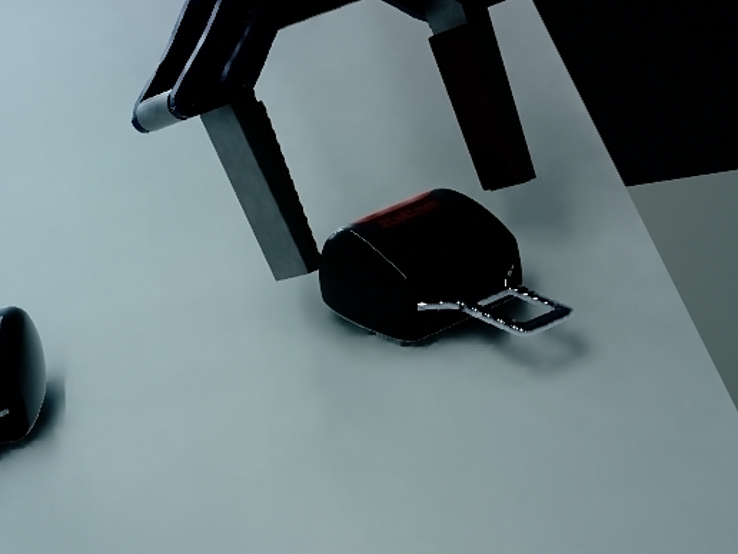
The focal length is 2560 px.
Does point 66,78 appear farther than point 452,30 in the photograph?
Yes

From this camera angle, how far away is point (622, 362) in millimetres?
762

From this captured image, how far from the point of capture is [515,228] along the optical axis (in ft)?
2.819

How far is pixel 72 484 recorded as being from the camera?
2.416 feet

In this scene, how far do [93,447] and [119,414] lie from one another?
2.0 centimetres

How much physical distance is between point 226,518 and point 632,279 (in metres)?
0.175

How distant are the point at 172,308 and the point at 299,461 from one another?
0.120 metres

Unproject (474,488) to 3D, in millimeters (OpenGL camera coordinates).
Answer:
(29, -58, -706)

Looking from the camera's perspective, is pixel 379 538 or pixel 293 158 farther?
pixel 293 158

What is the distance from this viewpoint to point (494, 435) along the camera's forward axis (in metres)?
0.732

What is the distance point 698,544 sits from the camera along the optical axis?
0.666m

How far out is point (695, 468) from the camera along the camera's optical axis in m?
0.701

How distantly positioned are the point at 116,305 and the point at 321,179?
11.0cm

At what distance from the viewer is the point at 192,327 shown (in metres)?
0.821

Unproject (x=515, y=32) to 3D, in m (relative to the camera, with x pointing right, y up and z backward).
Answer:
(0.059, 0.099, -1.031)

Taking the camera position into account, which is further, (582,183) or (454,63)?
(582,183)

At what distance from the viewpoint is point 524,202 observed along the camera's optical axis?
0.878m

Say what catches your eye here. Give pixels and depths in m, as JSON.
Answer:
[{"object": "black buckle", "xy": [426, 256], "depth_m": 0.786}]
